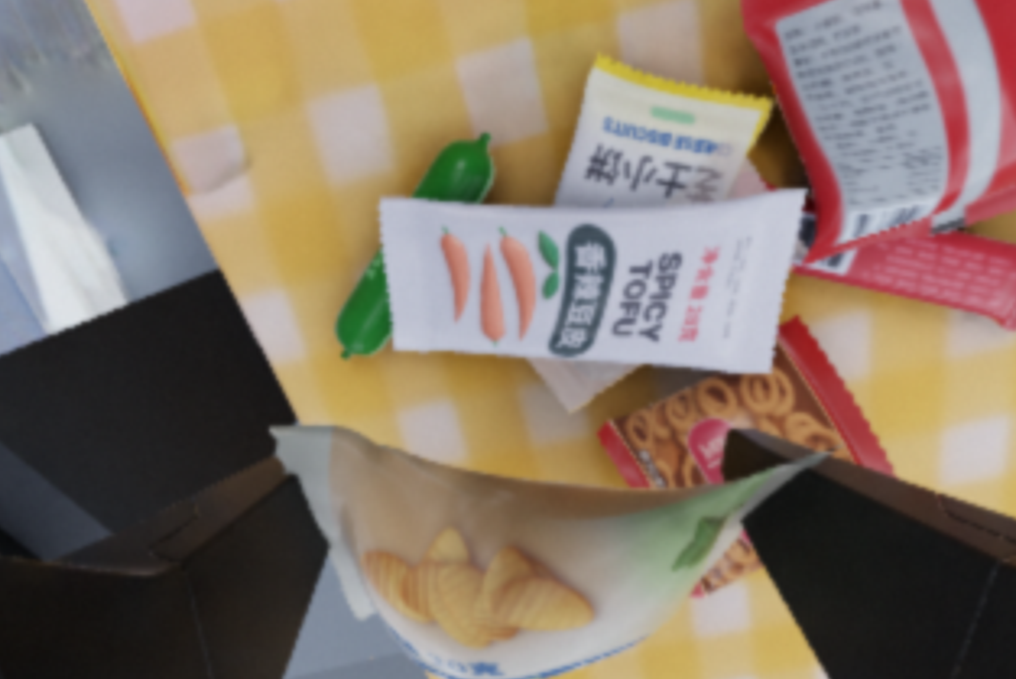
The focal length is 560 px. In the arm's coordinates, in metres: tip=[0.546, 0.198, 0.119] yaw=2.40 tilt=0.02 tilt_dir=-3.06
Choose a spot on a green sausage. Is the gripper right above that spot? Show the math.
Green sausage: at (368, 300)
Where the gripper would land: (500, 330)
Error right in the image ≈ -0.047 m
Error up in the image ≈ 0.011 m
Image right, in the arm's axes = (cos(yaw), sin(yaw)) = (cos(2.40), sin(2.40)) = (-0.737, 0.675)
Image up, in the arm's axes = (-sin(yaw), cos(yaw)) = (-0.675, -0.737)
Move = error right × image right + error up × image up = -0.047 × (-0.737, 0.675) + 0.011 × (-0.675, -0.737) = (0.027, -0.040) m
New position = tip + move = (0.546, 0.198) + (0.027, -0.040) = (0.573, 0.158) m
Distance to move = √(0.027² + (-0.040)²) = 0.048 m
Lined up (within 0.02 m)? 0.048 ≥ 0.02, so no
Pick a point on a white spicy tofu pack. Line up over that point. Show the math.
White spicy tofu pack: at (443, 268)
Where the gripper would land: (500, 330)
Error right in the image ≈ -0.020 m
Error up in the image ≈ 0.023 m
Image right, in the arm's axes = (cos(yaw), sin(yaw)) = (cos(2.40), sin(2.40)) = (-0.737, 0.675)
Image up, in the arm's axes = (-sin(yaw), cos(yaw)) = (-0.675, -0.737)
Move = error right × image right + error up × image up = -0.020 × (-0.737, 0.675) + 0.023 × (-0.675, -0.737) = (-0.001, -0.030) m
New position = tip + move = (0.546, 0.198) + (-0.001, -0.030) = (0.545, 0.168) m
Distance to move = √((-0.001)² + (-0.030)²) = 0.030 m
Already lined up (within 0.02 m)? 0.030 ≥ 0.02, so no
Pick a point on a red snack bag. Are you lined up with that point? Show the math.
Red snack bag: at (946, 131)
Where the gripper would land: (500, 330)
Error right in the image ≈ 0.128 m
Error up in the image ≈ 0.060 m
Image right, in the arm's axes = (cos(yaw), sin(yaw)) = (cos(2.40), sin(2.40)) = (-0.737, 0.675)
Image up, in the arm's axes = (-sin(yaw), cos(yaw)) = (-0.675, -0.737)
Move = error right × image right + error up × image up = 0.128 × (-0.737, 0.675) + 0.060 × (-0.675, -0.737) = (-0.135, 0.042) m
New position = tip + move = (0.546, 0.198) + (-0.135, 0.042) = (0.411, 0.240) m
Distance to move = √((-0.135)² + 0.042²) = 0.141 m
Lined up (within 0.02 m)? 0.141 ≥ 0.02, so no
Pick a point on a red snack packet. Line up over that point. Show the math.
Red snack packet: at (981, 281)
Where the gripper would land: (500, 330)
Error right in the image ≈ 0.170 m
Error up in the image ≈ 0.012 m
Image right, in the arm's axes = (cos(yaw), sin(yaw)) = (cos(2.40), sin(2.40)) = (-0.737, 0.675)
Image up, in the arm's axes = (-sin(yaw), cos(yaw)) = (-0.675, -0.737)
Move = error right × image right + error up × image up = 0.170 × (-0.737, 0.675) + 0.012 × (-0.675, -0.737) = (-0.133, 0.106) m
New position = tip + move = (0.546, 0.198) + (-0.133, 0.106) = (0.413, 0.304) m
Distance to move = √((-0.133)² + 0.106²) = 0.170 m
Already lined up (within 0.02 m)? 0.170 ≥ 0.02, so no
